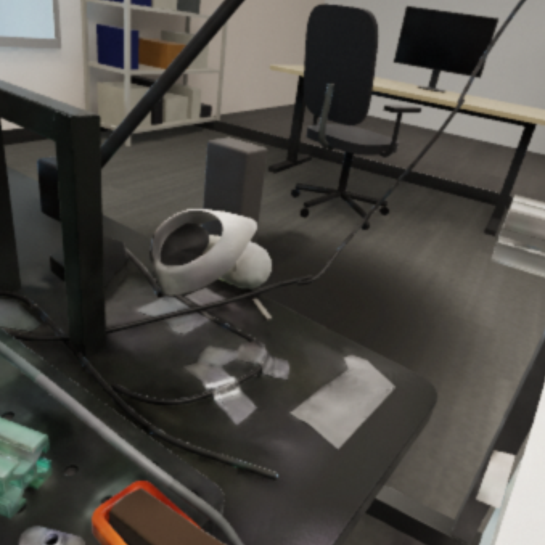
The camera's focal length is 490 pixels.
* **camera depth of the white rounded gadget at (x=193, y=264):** 38.1 centimeters
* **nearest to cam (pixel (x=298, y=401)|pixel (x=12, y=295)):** Pixel (x=298, y=401)
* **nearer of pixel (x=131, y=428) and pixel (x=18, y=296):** Pixel (x=131, y=428)
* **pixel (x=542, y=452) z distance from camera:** 14.8 centimeters
